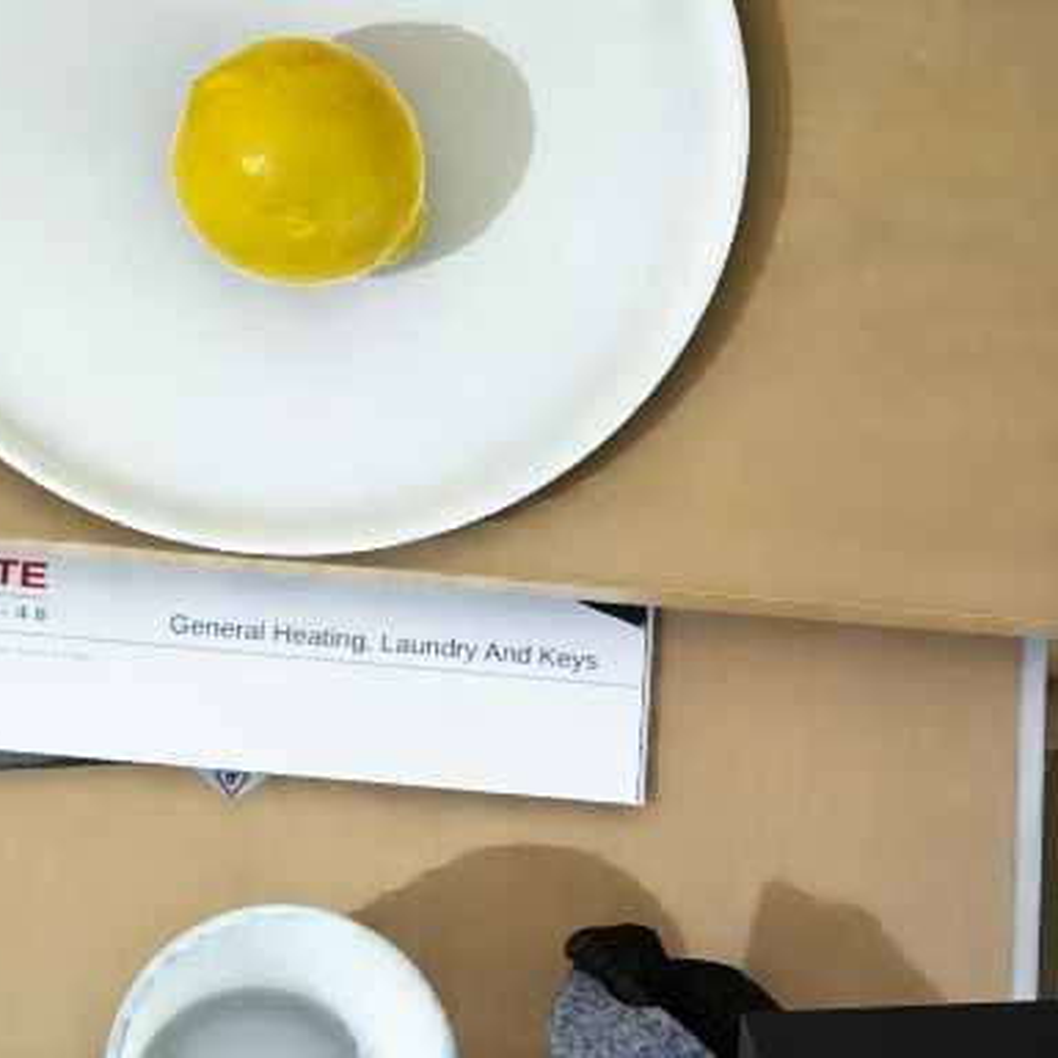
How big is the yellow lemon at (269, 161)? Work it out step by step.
Real span ≈ 6.9 cm
Edge pixels: (170, 161), (423, 161)
Span in the image = 423 - 170 = 253 px
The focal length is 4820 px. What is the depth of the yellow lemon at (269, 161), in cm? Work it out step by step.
Depth = focal length × real span / span in the image = 4820 × 6.9 / 253 = 131.5 cm
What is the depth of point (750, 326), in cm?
137.2
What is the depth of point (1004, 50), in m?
1.40
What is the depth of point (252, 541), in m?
1.32
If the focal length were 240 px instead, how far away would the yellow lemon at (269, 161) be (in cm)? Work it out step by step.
Depth = focal length × real span / span in the image = 240 × 6.9 / 253 = 6.5 cm
